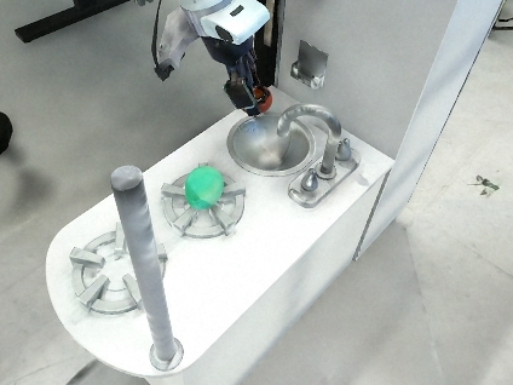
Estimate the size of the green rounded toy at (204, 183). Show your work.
Real size ≈ 6.7 cm
Opposite edges: (204, 166), (204, 209)
Size in pixels = 209 − 166 = 43 px
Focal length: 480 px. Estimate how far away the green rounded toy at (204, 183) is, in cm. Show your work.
Depth = focal length × real size / size in pixels = 480 × 6.7 / 43 = 74.8 cm
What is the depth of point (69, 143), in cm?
147.8
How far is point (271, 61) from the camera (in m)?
1.20
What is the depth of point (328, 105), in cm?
91.9
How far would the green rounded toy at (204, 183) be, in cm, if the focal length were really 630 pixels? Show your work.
Depth = focal length × real size / size in pixels = 630 × 6.7 / 43 = 98.2 cm
